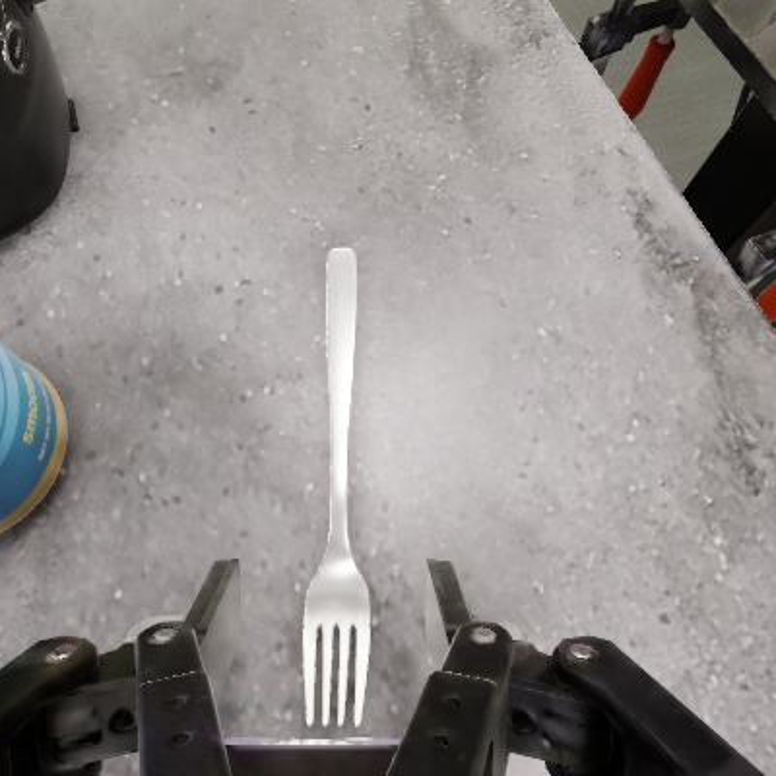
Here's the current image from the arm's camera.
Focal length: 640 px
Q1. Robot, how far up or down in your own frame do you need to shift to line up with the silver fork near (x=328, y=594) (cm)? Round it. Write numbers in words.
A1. Two centimetres down

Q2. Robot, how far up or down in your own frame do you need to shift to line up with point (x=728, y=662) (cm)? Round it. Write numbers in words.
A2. Four centimetres down

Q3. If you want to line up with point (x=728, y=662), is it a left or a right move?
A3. Right

